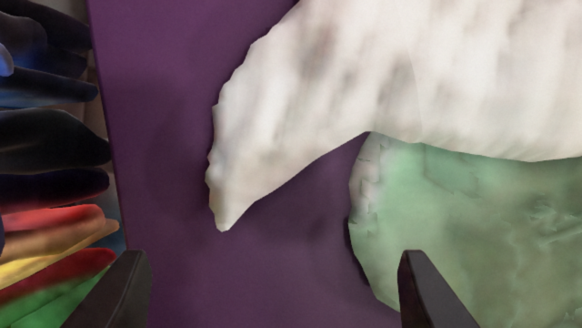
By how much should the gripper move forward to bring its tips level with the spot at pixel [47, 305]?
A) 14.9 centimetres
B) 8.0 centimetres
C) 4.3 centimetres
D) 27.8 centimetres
A)
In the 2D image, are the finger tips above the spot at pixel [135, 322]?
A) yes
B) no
A)
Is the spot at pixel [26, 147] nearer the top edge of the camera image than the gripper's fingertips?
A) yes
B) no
A)
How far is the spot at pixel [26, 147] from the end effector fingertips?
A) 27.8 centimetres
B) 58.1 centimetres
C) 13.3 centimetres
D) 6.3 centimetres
A)
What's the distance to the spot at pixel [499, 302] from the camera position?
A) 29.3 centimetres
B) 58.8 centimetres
A)
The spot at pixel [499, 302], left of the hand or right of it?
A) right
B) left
A)
